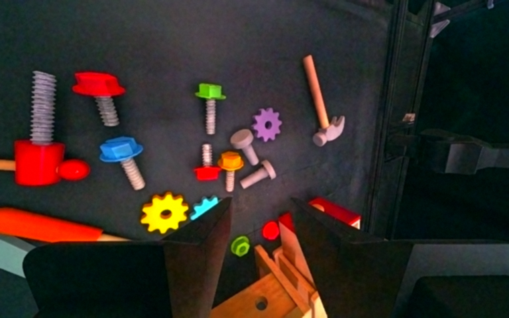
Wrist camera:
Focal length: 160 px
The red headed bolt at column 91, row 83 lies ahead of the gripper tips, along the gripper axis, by 5 cm.
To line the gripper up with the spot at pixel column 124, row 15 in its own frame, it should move 13 cm to the left and 16 cm up.
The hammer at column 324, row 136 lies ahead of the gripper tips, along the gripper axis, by 20 cm.
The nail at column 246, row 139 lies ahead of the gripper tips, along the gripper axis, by 11 cm.
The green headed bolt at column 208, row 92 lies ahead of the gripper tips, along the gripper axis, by 10 cm.
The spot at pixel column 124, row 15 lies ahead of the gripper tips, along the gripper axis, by 10 cm.
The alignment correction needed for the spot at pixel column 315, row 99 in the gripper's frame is 11 cm to the right and 9 cm up.
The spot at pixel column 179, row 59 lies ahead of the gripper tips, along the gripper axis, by 12 cm.
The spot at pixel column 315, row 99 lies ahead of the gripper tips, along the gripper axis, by 20 cm.
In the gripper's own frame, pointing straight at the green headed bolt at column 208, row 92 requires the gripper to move up.
